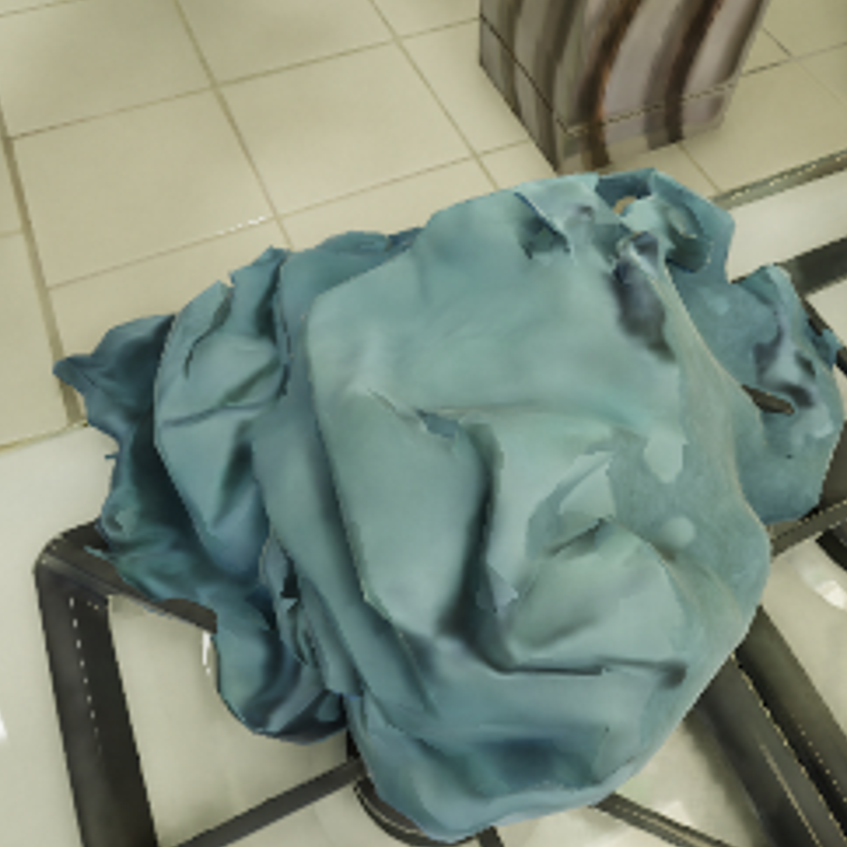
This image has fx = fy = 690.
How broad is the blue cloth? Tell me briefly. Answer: About 27.5 centimetres across.
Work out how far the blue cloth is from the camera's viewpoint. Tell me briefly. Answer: Around 19.3 centimetres.
